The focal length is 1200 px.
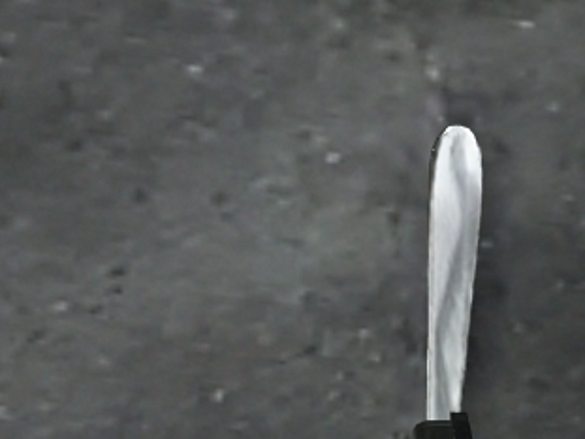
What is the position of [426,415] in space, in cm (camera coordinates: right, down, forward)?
(3.3, 4.8, 29.1)

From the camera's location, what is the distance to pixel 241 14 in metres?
0.271

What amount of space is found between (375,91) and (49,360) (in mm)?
100

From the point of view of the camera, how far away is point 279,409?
0.955 feet

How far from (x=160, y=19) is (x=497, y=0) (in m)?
0.075

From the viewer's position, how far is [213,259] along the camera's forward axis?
28.3 centimetres

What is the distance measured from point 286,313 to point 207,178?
0.037m

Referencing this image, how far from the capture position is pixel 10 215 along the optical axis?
0.282 metres

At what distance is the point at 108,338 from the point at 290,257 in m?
0.048

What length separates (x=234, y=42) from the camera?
272 mm

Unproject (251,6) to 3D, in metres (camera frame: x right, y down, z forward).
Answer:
(-0.009, -0.047, 0.270)

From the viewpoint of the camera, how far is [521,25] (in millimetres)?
269

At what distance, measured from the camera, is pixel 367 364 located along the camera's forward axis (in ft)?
0.945

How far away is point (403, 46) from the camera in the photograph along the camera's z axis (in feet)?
0.889

